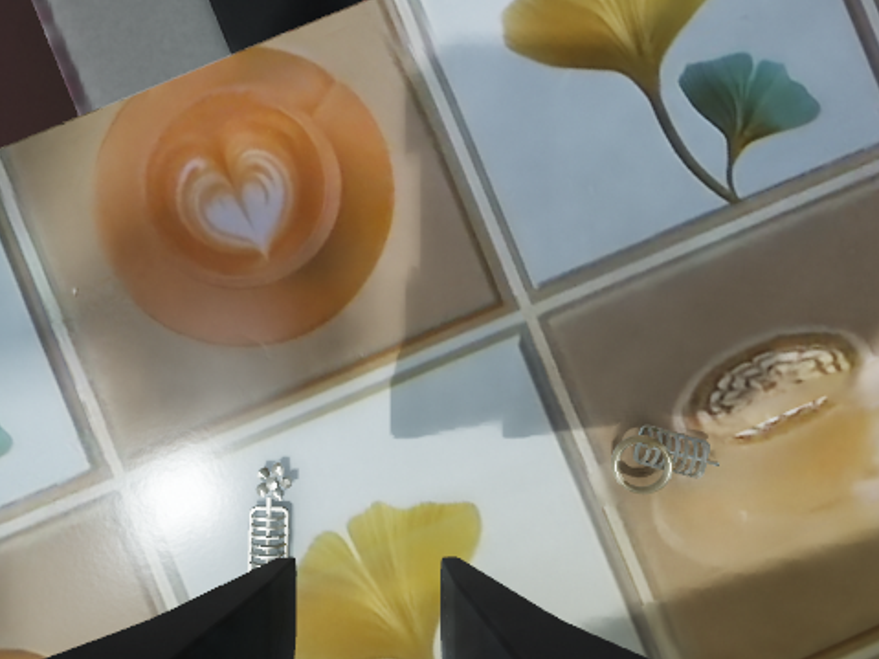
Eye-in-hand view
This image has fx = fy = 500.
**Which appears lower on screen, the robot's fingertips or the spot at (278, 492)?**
the robot's fingertips

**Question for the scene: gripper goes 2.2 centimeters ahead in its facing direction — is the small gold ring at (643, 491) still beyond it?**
yes

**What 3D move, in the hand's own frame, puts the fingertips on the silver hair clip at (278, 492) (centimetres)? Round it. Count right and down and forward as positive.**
-2, 0, 4

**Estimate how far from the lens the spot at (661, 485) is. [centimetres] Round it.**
11

